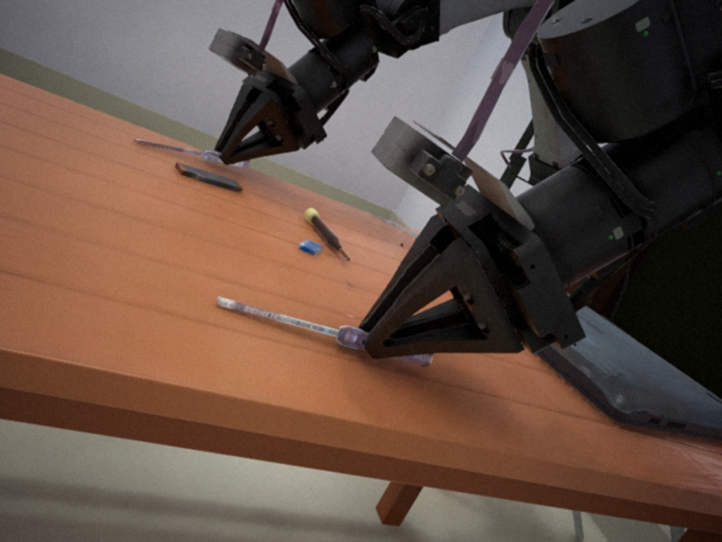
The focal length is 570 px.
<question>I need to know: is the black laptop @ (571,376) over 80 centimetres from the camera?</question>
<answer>no</answer>
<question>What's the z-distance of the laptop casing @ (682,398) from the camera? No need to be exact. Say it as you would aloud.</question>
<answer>forty-seven centimetres</answer>
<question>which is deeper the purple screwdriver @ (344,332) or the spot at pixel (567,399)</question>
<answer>the spot at pixel (567,399)</answer>
